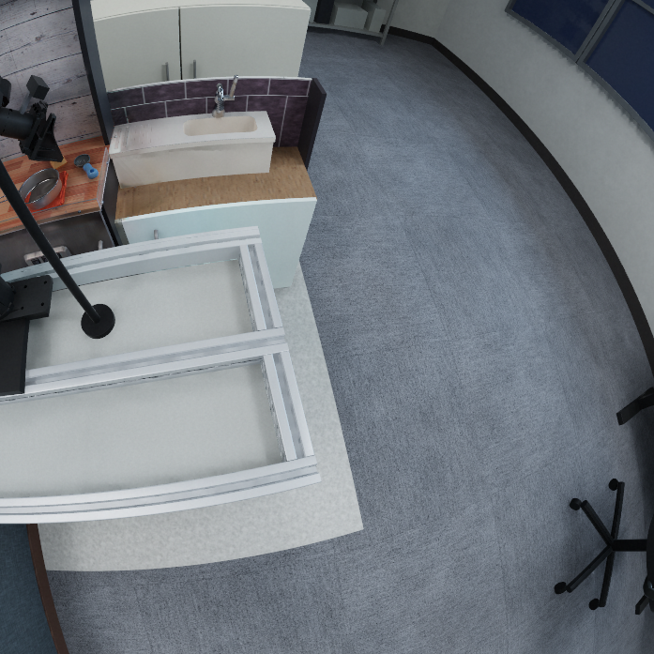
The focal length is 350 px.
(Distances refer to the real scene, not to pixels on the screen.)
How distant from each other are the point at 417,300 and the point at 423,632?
1202 mm

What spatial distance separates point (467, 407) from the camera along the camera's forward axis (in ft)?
3.92

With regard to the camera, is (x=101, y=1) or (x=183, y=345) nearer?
(x=183, y=345)

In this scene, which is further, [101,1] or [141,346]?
[101,1]

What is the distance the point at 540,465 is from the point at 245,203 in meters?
1.42

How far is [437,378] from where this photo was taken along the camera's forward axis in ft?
3.98

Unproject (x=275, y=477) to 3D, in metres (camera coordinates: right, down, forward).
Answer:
(-0.067, 0.205, 0.446)

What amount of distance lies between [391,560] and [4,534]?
1119 millimetres

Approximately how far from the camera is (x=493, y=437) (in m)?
1.17

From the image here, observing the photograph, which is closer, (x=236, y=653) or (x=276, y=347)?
(x=276, y=347)

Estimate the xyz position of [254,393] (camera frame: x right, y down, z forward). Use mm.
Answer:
(-108, 100, 515)

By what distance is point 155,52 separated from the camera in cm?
85.6

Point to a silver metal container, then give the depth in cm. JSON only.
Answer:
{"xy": [45, 181], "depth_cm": 51.9}

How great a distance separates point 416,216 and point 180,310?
4.211 ft

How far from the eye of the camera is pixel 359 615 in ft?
2.68

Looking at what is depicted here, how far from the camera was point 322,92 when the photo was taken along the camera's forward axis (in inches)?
26.46

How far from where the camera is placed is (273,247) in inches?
37.18

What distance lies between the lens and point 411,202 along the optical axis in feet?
5.16
